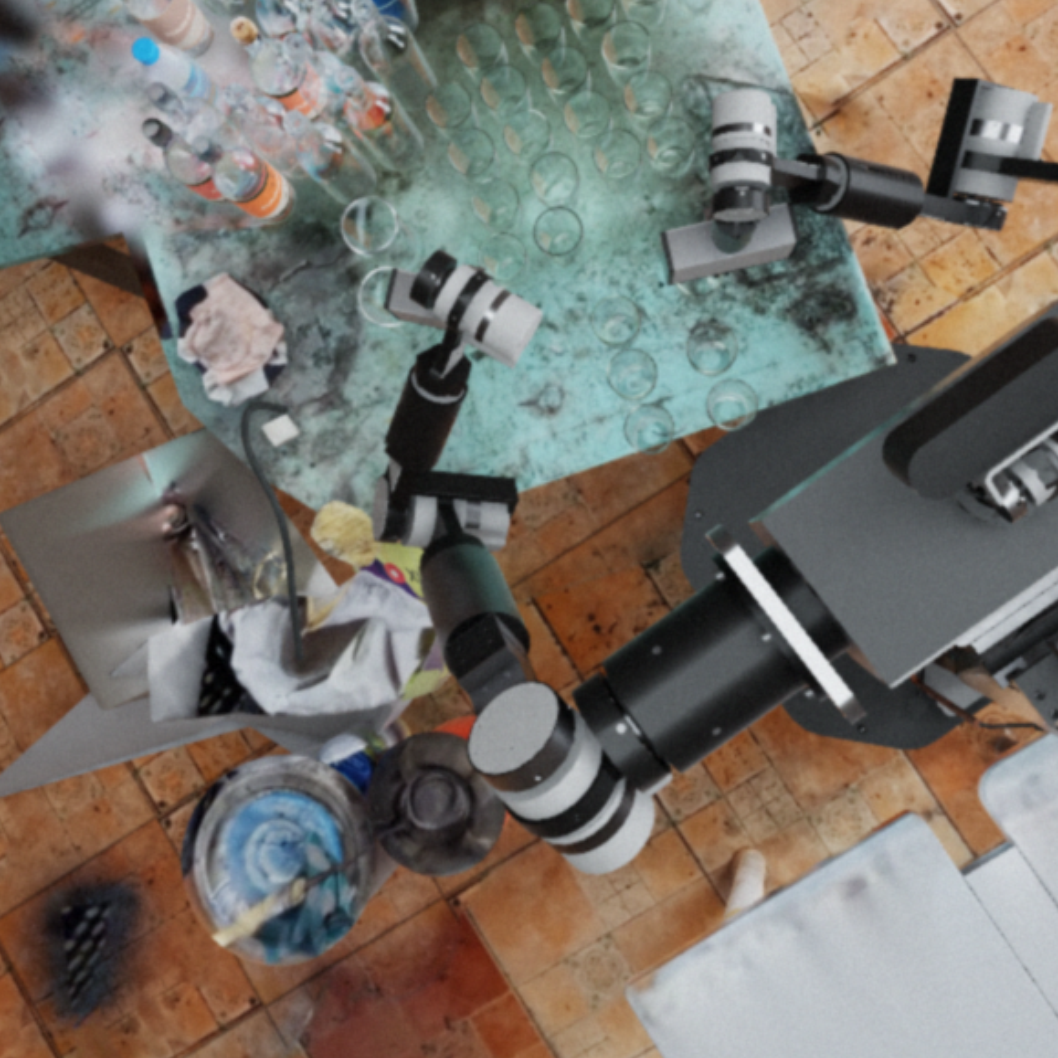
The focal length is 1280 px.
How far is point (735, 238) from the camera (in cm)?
128.2
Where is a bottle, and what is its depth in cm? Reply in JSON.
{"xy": [262, 192], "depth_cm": 162.7}
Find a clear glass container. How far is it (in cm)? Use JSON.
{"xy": [589, 21], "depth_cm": 168.7}
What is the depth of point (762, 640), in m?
1.073
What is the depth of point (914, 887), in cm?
152.6
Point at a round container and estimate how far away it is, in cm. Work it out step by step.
Position in the image: (282, 823)
Edges: (206, 929), (356, 786)
Span in pixels = sqrt((356 - 206)^2 + (929 - 786)^2) = 207 px
True span ≈ 32.6 cm
Distance = focal length * true span / span in pixels = 1280 * 32.6 / 207 = 201.6 cm
